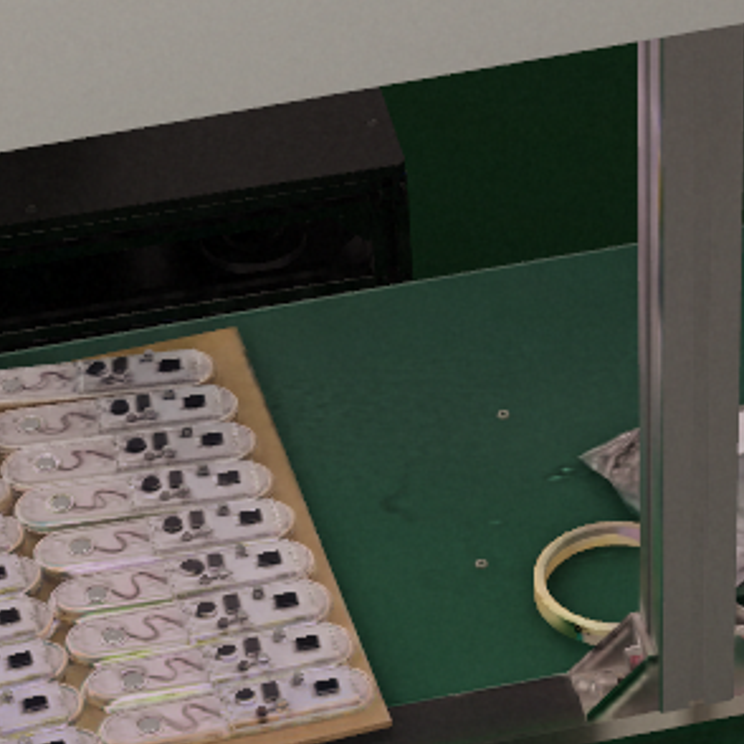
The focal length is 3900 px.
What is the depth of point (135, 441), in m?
2.202
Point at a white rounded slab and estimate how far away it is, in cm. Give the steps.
Position in the image: (173, 717)
Endpoints: (101, 738), (374, 684)
Size in pixels = sqrt((374 - 101)**2 + (738 - 684)**2) = 278 px
Real size ~ 14.5 cm
Depth = focal length * real size / size in pixels = 3900 * 14.5 / 278 = 203.4 cm
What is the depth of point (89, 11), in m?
1.286
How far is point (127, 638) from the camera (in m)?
2.074
